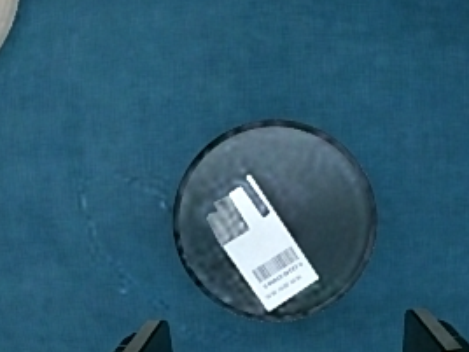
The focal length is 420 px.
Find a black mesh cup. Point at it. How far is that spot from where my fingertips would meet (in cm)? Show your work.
Where the fingertips would meet: pixel (287, 334), depth ~ 15.2 cm
Black mesh cup: pixel (256, 244), depth ~ 16.5 cm
Forward = object depth - fingertip depth = 16.5 - 15.2 = 1.3 cm
Right of the fingertips ~ -1.2 cm
Down from the fingertips ~ -3.3 cm
Straight-line distance = sqrt(forward**2 + right**2 + down**2) = sqrt(1.3**2 + (-1.2)**2 + (-3.3)**2) = 3.7 cm
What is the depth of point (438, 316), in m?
0.279
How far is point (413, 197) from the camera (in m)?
0.262
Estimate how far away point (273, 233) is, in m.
0.164
